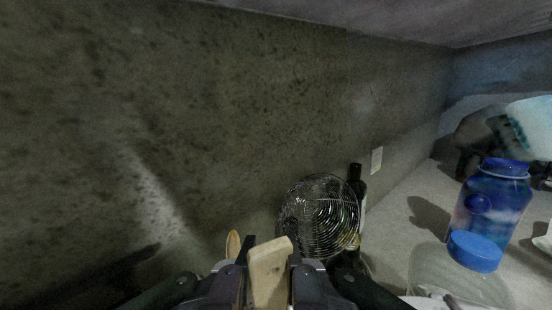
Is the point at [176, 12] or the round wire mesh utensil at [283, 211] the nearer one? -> The point at [176, 12].
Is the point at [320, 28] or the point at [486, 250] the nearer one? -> The point at [486, 250].
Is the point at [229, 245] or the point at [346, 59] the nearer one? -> The point at [229, 245].
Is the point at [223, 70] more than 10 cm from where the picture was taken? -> Yep.
